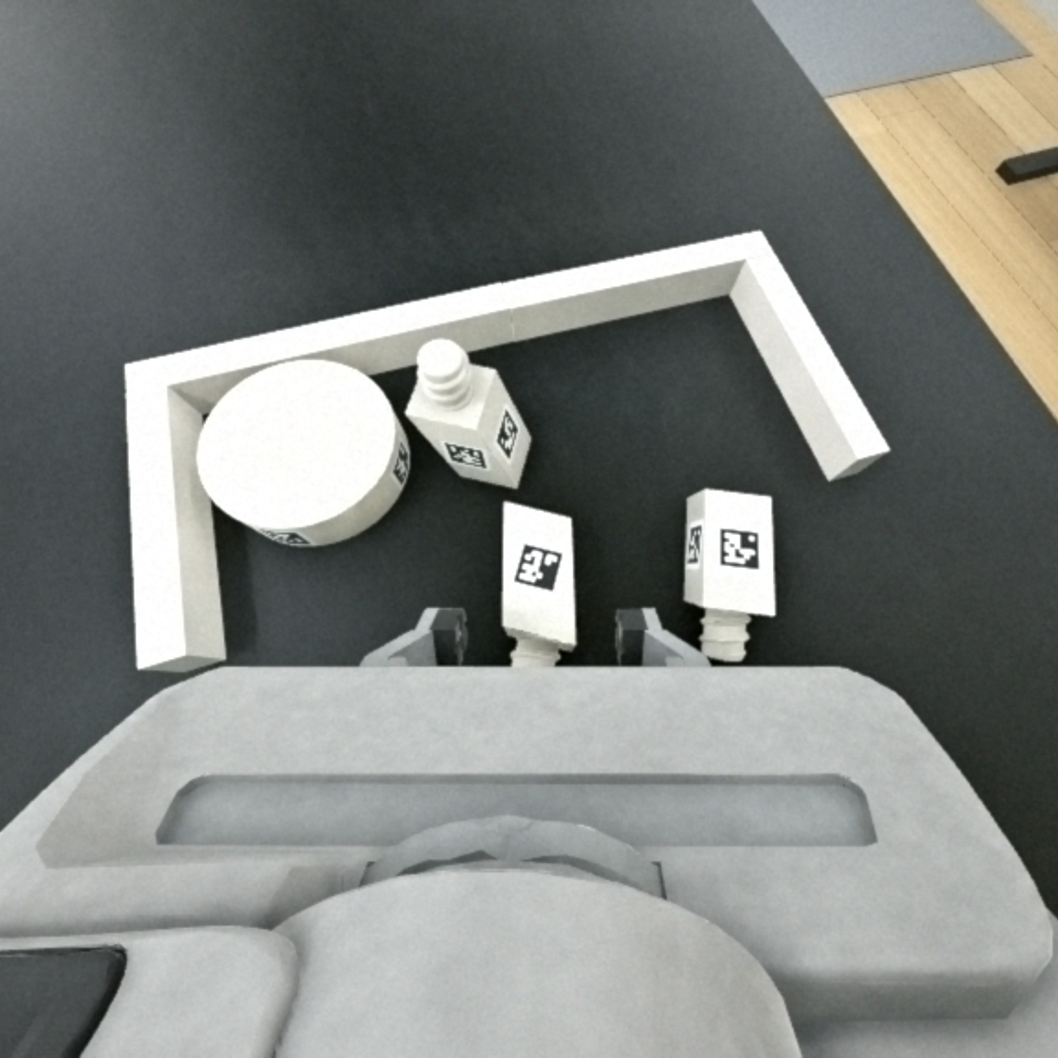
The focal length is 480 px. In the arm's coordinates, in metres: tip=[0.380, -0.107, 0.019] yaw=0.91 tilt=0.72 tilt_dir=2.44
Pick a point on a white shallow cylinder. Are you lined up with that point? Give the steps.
White shallow cylinder: at (320, 456)
Where the gripper would land if lowered vertically: (541, 630)
Gap right in the picture ≈ -0.115 m
Gap up in the picture ≈ 0.088 m
Picture right, in the arm's axes = (cos(yaw), sin(yaw)) = (cos(0.91), sin(0.91)) = (0.614, 0.790)
Picture up, in the arm's axes = (-sin(yaw), cos(yaw)) = (-0.790, 0.614)
Move = gap right · picture right + gap up · picture up = -0.115 · (0.614, 0.790) + 0.088 · (-0.790, 0.614) = (-0.140, -0.037) m
Goal = tip + move = (0.380, -0.107) + (-0.140, -0.037) = (0.240, -0.144) m
Distance to move = √((-0.140)² + (-0.037)²) = 0.145 m
Lined up (within 0.02 m)? 0.145 ≥ 0.02, so no
